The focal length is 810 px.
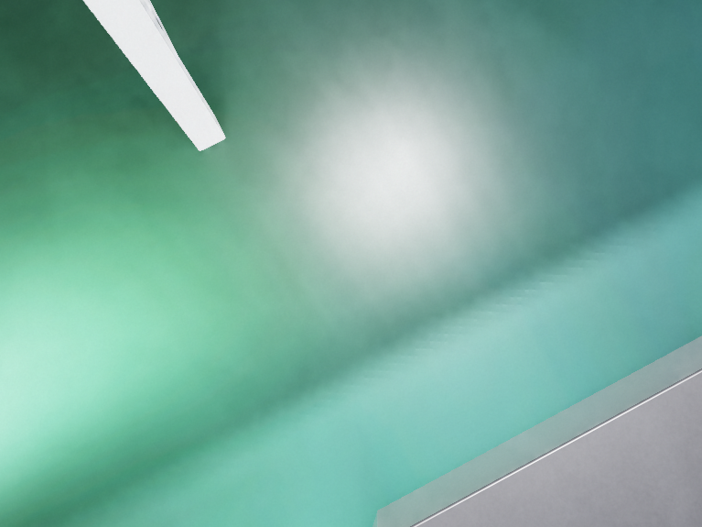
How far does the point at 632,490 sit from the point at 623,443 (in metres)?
0.045

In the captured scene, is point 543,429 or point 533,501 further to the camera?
point 543,429

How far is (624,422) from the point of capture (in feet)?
2.534

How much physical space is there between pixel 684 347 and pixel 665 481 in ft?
0.826

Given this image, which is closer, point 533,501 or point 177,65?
point 533,501

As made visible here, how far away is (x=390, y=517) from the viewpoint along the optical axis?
87.5cm

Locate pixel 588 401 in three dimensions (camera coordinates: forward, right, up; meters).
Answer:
(0.941, 0.281, -0.163)

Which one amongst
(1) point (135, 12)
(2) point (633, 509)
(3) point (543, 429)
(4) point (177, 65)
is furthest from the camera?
(3) point (543, 429)

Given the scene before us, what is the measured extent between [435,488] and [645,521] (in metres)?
0.241

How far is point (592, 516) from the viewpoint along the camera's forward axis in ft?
2.495

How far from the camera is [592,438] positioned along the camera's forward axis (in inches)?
30.36

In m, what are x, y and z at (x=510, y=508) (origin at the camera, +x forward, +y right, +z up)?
(0.764, 0.153, -0.234)

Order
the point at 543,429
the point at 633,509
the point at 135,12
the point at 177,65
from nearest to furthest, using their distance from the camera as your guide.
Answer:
the point at 135,12, the point at 633,509, the point at 177,65, the point at 543,429

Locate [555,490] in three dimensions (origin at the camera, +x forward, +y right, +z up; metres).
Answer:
(0.765, 0.196, -0.218)

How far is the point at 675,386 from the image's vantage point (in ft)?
2.545

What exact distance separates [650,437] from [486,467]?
180 millimetres

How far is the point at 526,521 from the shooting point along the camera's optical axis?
76.2 centimetres

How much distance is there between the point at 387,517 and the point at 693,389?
35.0 cm

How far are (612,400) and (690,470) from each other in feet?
0.392

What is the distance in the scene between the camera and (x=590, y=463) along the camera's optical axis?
768mm

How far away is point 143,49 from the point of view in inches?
30.51

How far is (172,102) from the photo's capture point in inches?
35.73

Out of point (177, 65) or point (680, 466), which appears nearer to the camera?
point (680, 466)
